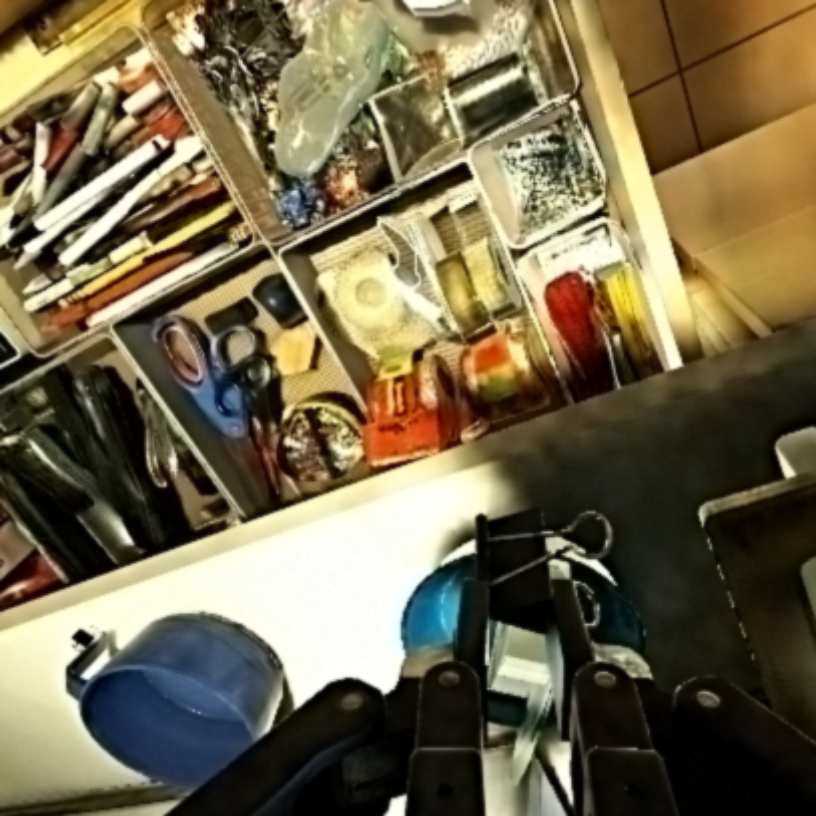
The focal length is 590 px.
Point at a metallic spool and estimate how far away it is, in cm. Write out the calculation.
Pixel: (492, 107)
Endpoints: (451, 117), (540, 71)
Size in the image = sqrt((540 - 451)^2 + (117 - 71)^2) = 100 px
Real size: about 5.8 cm
Distance from the camera = focal length * real size / size in the image = 590 * 5.8 / 100 = 34.2 cm
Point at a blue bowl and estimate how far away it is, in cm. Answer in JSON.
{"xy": [189, 708], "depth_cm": 40.5}
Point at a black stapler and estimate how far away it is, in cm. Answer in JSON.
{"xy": [49, 442], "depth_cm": 50.7}
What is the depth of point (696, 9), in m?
0.940
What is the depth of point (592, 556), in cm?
15.3
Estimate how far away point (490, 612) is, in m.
0.153
